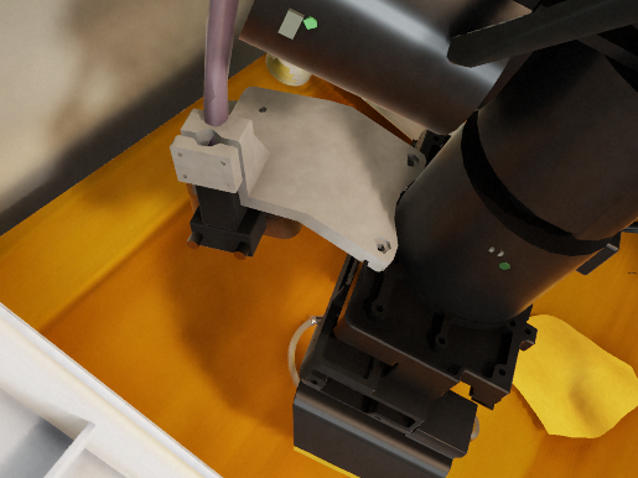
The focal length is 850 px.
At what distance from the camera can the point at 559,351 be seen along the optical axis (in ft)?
1.413

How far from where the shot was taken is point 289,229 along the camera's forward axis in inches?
11.71

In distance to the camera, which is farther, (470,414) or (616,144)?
(470,414)

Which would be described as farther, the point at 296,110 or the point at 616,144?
the point at 296,110

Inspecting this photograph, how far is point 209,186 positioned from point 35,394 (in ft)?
0.330

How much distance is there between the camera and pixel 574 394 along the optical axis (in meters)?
0.428

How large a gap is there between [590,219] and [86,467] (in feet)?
0.464

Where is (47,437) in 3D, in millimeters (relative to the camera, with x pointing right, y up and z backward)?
(-59, -43, -184)

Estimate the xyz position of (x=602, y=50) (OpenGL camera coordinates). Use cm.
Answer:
(6.5, 4.3, -19.5)

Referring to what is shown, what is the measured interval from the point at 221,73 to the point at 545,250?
0.107 m

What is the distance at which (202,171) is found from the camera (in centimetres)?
25.9

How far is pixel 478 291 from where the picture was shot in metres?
0.262

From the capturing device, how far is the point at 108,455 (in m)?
0.183

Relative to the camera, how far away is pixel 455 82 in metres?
0.201

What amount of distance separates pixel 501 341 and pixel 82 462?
14.9cm

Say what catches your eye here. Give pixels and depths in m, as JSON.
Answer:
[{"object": "yellow cloth", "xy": [566, 385], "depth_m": 0.423}]

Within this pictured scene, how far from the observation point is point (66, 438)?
0.186m

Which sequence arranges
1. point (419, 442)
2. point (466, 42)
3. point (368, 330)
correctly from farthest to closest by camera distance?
point (419, 442), point (368, 330), point (466, 42)
